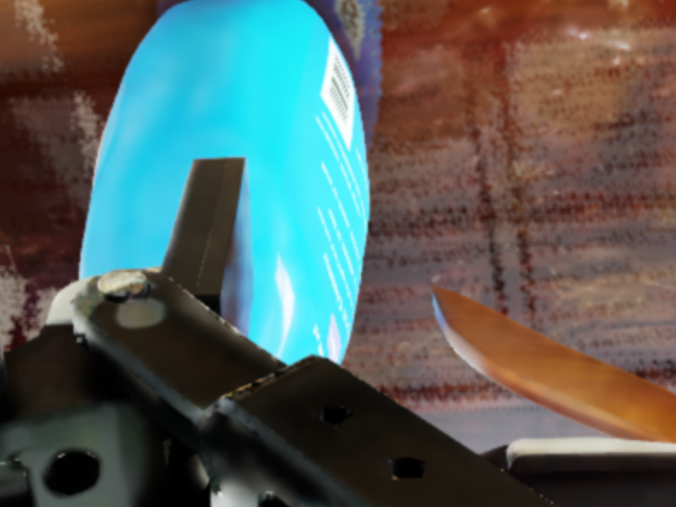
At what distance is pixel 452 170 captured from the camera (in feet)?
1.594

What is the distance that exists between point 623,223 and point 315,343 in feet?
0.621

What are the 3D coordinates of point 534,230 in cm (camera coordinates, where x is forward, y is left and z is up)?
(50.5, -8.5, 1.0)

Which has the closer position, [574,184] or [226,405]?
[226,405]

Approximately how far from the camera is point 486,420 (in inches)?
23.59

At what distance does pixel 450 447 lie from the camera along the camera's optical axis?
90 millimetres

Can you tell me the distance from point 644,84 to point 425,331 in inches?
6.51

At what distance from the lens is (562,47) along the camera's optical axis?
0.440 metres

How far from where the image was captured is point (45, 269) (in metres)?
0.546

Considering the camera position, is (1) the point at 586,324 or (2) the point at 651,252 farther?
(1) the point at 586,324

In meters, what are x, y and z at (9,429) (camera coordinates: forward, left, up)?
(0.111, 0.031, -0.016)

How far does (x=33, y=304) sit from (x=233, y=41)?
0.222m

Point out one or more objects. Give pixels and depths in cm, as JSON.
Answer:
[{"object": "brown wooden hanger", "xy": [635, 401], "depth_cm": 37.5}]

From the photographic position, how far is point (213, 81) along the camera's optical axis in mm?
380

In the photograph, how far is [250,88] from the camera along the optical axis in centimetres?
37.9

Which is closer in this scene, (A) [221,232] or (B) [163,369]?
(B) [163,369]

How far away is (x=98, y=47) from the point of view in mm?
457

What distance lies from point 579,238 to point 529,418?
0.416 feet
